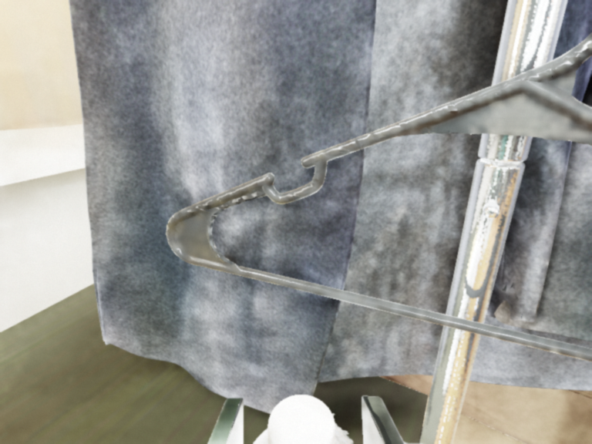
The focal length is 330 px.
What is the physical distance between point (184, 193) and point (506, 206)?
0.765 feet

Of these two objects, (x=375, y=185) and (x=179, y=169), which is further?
(x=375, y=185)

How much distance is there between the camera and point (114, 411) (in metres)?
0.360

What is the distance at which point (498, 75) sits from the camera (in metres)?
0.166

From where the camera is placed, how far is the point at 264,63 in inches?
7.82

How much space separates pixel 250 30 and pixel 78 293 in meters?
0.552

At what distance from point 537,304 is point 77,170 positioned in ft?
2.629

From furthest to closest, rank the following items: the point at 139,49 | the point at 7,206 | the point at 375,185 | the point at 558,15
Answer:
1. the point at 7,206
2. the point at 375,185
3. the point at 139,49
4. the point at 558,15

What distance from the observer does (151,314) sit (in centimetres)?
35.2

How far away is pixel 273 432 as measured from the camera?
0.435 ft

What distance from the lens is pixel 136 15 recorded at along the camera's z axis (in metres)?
0.233

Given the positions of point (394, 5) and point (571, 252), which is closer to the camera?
point (571, 252)

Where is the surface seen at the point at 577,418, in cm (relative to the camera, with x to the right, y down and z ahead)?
(33.4, 23.3, 39.4)

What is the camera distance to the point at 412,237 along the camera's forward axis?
1.029ft

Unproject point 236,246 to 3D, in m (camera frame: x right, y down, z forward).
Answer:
(-0.048, 0.019, 0.264)

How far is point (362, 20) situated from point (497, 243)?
5.68 inches

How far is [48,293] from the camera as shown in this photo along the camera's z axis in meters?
0.701

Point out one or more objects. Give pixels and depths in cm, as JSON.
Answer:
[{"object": "clothes rack", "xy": [479, 257], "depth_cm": 19.7}, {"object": "hanger", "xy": [529, 111], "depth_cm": 14.6}]
